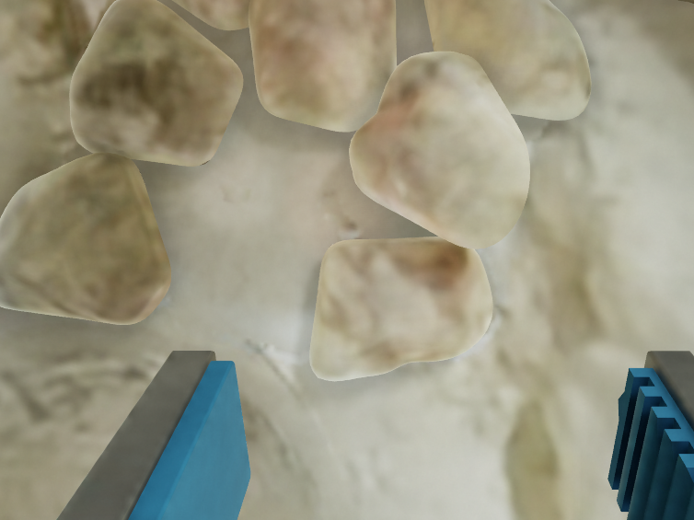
The spot at pixel (x=600, y=435): how do the jaws need to move on all three axes to get there, in centimeters? Round it. Digits only. Use signs: + is right and up and forward. [+5, -6, +6]
Guess how far the spot at pixel (x=14, y=415) is from the lens. [centimeters] Round it. Digits only. 17
Along the gripper's axis, how far is the spot at pixel (x=352, y=475) ahead of the jaws, in centimeters? Round it. Digits only. 7
Sideways, where's the spot at pixel (x=14, y=415) compared to the fingertips, in centimeters? Round it. Digits only. Positive means right. -12
In this picture, the spot at pixel (x=352, y=475) is left of the gripper or right? left
